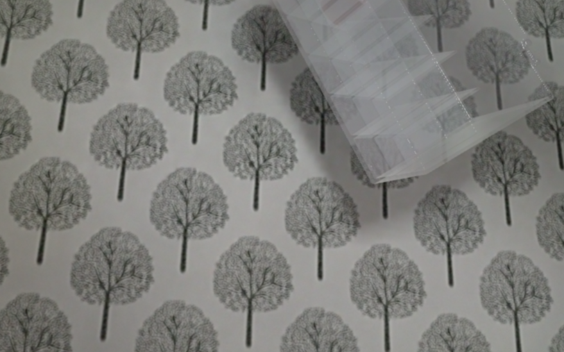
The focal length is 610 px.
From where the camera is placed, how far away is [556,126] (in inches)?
17.82

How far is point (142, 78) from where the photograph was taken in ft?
1.410

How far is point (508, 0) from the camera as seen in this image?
1.582 feet

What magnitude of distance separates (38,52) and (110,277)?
16.6cm

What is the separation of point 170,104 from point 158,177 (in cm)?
5.4

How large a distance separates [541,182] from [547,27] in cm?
13.0

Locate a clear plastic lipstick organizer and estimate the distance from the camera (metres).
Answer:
[446, 65], 0.403 metres

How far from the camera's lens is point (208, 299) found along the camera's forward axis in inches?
15.30

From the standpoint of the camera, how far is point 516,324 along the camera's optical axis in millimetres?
404

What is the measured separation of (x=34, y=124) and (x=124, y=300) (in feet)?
0.436

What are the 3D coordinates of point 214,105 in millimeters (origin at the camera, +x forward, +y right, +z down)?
(429, -47, -49)

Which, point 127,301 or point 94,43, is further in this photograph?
point 94,43

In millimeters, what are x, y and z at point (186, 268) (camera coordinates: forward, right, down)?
(393, -61, 59)

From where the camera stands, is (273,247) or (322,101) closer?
(273,247)

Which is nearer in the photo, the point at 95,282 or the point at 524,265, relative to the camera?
the point at 95,282

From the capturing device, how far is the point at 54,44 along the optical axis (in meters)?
0.430

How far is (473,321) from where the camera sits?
1.319 feet

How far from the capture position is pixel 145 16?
444 mm
